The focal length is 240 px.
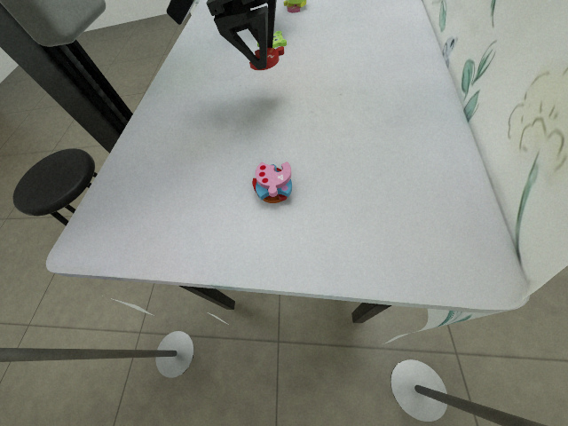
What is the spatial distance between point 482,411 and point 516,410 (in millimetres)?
459

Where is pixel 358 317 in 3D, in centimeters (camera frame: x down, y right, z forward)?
(34.5, 23.5, 80.9)

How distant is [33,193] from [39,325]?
674mm

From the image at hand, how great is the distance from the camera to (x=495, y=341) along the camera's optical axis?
86.3 centimetres

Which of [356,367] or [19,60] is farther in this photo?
[356,367]

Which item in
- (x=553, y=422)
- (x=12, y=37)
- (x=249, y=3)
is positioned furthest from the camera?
(x=553, y=422)

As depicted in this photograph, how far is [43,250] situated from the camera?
1.221 meters

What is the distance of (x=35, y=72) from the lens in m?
0.514

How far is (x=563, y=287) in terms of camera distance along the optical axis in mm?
929

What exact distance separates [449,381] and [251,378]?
2.135ft

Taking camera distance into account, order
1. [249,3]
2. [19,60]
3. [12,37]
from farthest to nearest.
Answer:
[19,60] → [12,37] → [249,3]

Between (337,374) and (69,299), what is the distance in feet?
4.135

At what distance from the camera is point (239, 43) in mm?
325

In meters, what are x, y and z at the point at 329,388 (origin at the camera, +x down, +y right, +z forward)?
(0.599, 0.146, 0.827)

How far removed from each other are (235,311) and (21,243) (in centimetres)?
140.3

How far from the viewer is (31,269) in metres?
1.168

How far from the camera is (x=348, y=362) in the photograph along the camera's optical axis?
2.821 feet

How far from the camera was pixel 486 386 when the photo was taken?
0.805m

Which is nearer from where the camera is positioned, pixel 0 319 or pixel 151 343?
pixel 151 343

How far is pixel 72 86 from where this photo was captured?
0.542 meters

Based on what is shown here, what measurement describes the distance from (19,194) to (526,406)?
1.836m

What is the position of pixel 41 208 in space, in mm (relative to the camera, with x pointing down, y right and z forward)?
(-16, -872, 766)

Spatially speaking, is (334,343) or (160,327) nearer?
(334,343)
